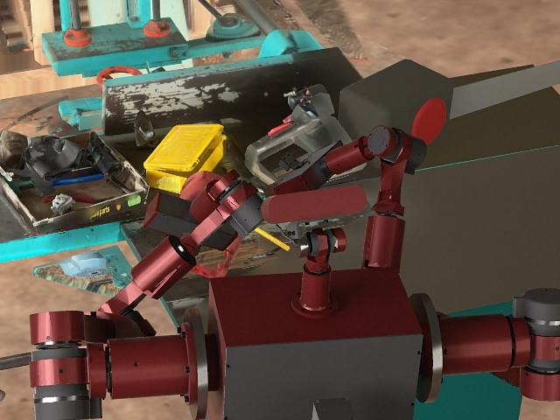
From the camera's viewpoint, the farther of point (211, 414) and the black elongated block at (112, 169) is the black elongated block at (112, 169).
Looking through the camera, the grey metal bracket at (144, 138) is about 11.6 ft away.
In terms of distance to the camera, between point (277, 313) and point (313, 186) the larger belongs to point (313, 186).
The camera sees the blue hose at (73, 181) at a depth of 11.1 ft.
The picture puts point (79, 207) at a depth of 10.9 ft.
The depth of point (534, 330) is 8.5 ft.
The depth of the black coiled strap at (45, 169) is 11.0 ft.
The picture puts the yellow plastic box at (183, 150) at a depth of 11.3 ft.
